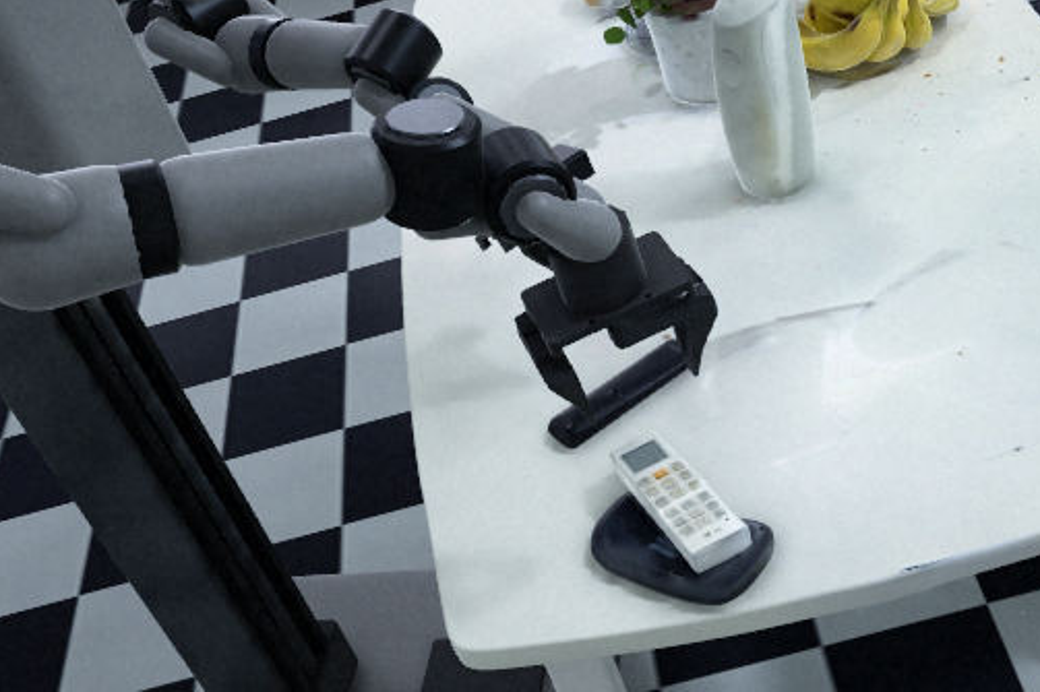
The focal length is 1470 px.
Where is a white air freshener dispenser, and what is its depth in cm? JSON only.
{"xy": [759, 112], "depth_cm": 132.7}
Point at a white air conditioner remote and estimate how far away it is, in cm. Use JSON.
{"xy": [710, 525], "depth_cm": 105.4}
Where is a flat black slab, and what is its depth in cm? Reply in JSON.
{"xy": [666, 571], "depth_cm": 105.9}
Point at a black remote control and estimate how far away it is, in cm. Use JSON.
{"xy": [658, 368], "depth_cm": 123.3}
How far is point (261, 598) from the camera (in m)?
1.604
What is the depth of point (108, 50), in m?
1.189
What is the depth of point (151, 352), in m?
1.416
